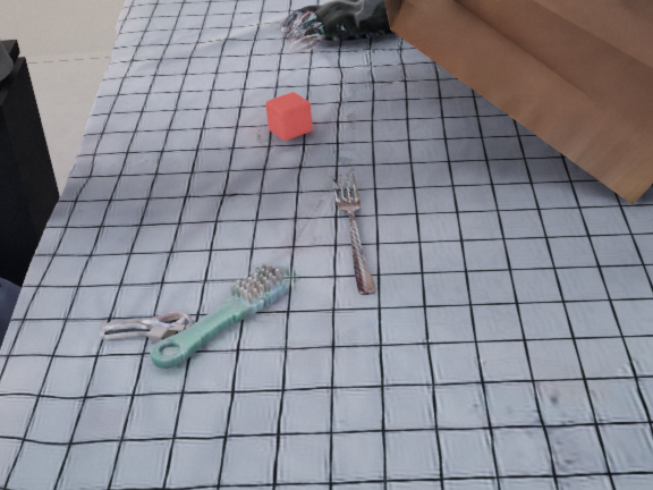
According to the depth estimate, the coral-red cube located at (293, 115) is 43.5 in from the camera.
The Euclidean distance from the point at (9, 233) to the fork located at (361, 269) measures 24.4 in.
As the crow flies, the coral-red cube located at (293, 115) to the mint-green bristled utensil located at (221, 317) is 12.7 in.
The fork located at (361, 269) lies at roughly 35.8 in from the camera.
